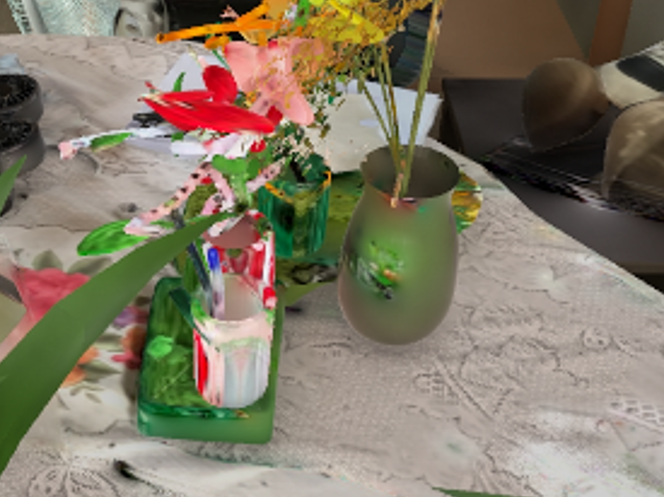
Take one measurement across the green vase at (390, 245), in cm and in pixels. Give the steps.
Actual span ~ 9.4 cm
Edge pixels: (343, 244), (458, 247)
Span in pixels = sqrt((458 - 343)**2 + (247 - 244)**2) = 115 px
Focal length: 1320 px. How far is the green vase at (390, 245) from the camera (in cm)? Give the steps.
Distance = focal length * actual span / span in pixels = 1320 * 9.4 / 115 = 107.9 cm
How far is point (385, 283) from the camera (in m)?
1.071
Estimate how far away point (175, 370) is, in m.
1.058
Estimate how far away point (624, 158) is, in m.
1.732
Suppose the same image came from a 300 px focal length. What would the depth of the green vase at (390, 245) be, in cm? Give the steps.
Distance = focal length * actual span / span in pixels = 300 * 9.4 / 115 = 24.5 cm
